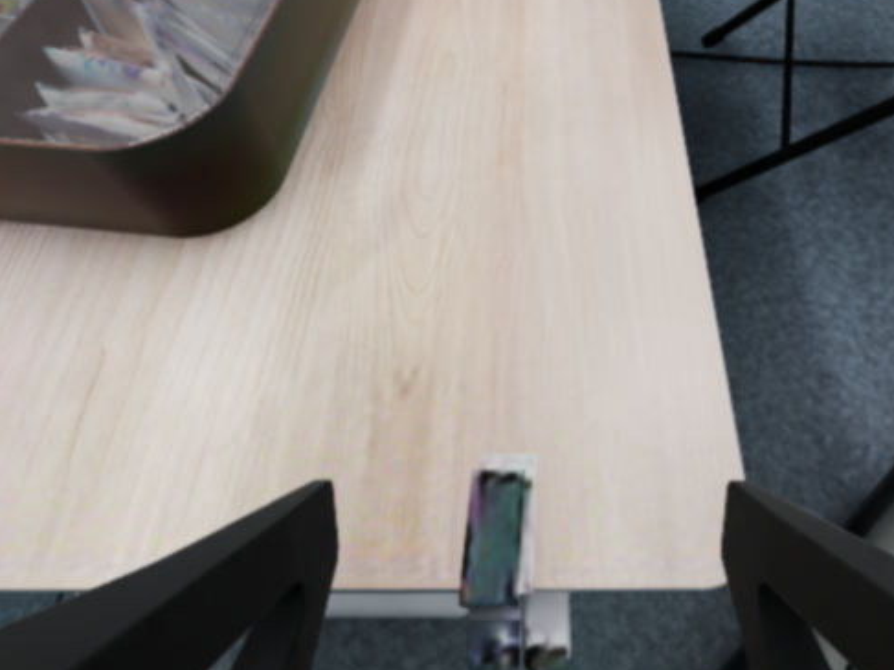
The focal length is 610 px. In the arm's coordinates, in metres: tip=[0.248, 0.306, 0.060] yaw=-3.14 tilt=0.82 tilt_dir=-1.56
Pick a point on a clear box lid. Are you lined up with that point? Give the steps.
Clear box lid: at (67, 26)
Where the gripper would land if lowered straight down: (530, 578)
Error right in the picture ≈ -0.209 m
Error up in the picture ≈ 0.216 m
Picture right, in the arm's axes = (cos(yaw), sin(yaw)) = (cos(-3.14), sin(-3.14)) = (-1.000, -0.002)
Picture up, in the arm's axes = (-sin(yaw), cos(yaw)) = (0.002, -1.000)
Move = error right × picture right + error up × picture up = -0.209 × (-1.000, -0.002) + 0.216 × (0.002, -1.000) = (0.209, -0.216) m
New position = tip + move = (0.248, 0.306) + (0.209, -0.216) = (0.457, 0.090) m
Length of the move = √(0.209² + (-0.216)²) = 0.301 m
Lined up (within 0.02 m)? 0.301 ≥ 0.02, so no
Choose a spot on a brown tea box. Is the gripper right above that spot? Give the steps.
Brown tea box: at (109, 189)
Where the gripper would land if lowered straight down: (530, 578)
Error right in the picture ≈ -0.174 m
Error up in the picture ≈ 0.139 m
Picture right, in the arm's axes = (cos(yaw), sin(yaw)) = (cos(-3.14), sin(-3.14)) = (-1.000, -0.002)
Picture up, in the arm's axes = (-sin(yaw), cos(yaw)) = (0.002, -1.000)
Move = error right × picture right + error up × picture up = -0.174 × (-1.000, -0.002) + 0.139 × (0.002, -1.000) = (0.174, -0.139) m
New position = tip + move = (0.248, 0.306) + (0.174, -0.139) = (0.422, 0.167) m
Length of the move = √(0.174² + (-0.139)²) = 0.223 m
Lined up (within 0.02 m)? 0.223 ≥ 0.02, so no
